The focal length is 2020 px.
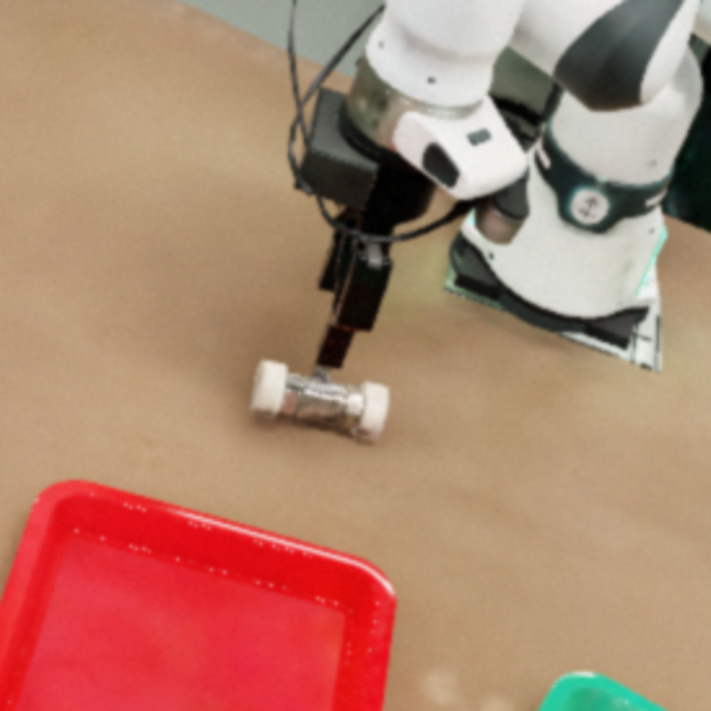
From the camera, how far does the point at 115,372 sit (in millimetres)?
1592

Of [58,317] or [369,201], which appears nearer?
[369,201]

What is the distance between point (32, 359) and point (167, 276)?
0.167 metres

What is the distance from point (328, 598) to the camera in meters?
1.468

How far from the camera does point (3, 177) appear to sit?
173.3 cm

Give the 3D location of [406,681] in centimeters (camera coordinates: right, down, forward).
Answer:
(3.6, 23.3, 143.8)

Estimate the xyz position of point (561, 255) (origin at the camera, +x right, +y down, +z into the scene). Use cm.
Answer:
(18.0, -8.7, 175.3)

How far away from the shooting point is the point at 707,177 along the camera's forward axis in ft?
9.128

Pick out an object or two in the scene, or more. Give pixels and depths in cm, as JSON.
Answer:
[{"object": "red tray", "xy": [164, 652], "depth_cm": 139.1}, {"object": "silver valve", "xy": [315, 395], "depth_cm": 158.6}]

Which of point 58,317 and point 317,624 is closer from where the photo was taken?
point 317,624

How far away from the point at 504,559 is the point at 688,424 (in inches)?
10.92

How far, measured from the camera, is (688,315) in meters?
1.872

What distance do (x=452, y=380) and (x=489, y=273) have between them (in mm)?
143

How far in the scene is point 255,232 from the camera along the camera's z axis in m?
1.777

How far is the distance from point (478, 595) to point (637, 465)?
0.778 feet

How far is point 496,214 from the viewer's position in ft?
4.528

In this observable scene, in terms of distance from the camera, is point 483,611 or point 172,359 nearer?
point 483,611

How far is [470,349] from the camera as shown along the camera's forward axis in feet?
5.714
